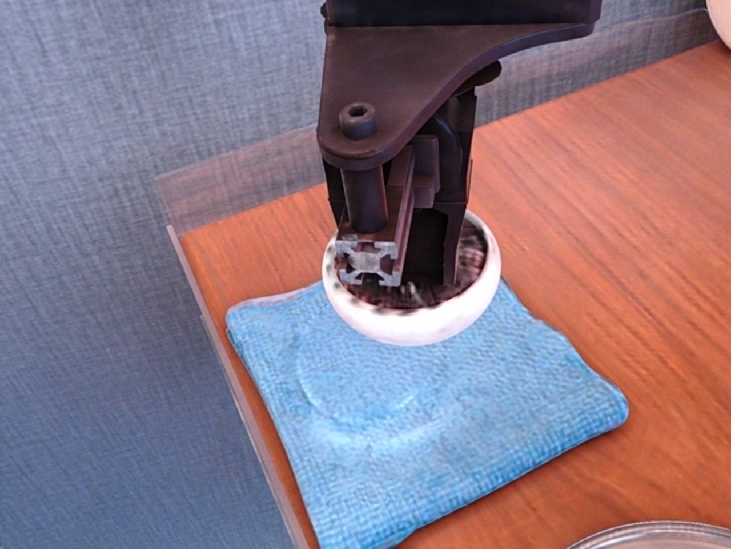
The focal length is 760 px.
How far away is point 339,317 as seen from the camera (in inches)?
10.96

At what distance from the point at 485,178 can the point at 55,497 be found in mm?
470

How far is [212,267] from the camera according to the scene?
32.0 cm

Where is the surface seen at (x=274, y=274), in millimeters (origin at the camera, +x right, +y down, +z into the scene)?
(-37, 0, 313)

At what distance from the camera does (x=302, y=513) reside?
0.773 ft

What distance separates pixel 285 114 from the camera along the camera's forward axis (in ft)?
1.386

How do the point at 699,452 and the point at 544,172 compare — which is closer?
the point at 699,452

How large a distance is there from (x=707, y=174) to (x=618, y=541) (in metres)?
0.196

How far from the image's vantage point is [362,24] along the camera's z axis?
0.133 m

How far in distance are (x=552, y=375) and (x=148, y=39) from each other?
260 mm

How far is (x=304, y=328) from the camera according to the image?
27.6cm

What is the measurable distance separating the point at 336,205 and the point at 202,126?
0.933ft

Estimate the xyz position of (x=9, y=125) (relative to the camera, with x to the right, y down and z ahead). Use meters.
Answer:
(-0.184, -0.077, 0.393)

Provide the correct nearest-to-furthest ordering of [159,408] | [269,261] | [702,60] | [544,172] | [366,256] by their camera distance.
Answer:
[366,256] → [269,261] → [544,172] → [702,60] → [159,408]

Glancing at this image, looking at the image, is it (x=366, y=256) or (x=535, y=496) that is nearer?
(x=366, y=256)

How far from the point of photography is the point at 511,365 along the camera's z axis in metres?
0.255

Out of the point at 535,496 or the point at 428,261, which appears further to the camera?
the point at 535,496

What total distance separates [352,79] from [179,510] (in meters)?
0.618

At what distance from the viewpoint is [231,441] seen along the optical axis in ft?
2.020

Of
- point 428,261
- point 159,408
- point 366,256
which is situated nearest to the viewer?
point 366,256

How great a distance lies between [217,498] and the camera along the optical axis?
668 mm

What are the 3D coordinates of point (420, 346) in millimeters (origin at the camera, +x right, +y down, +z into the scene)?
(19, 25, 265)
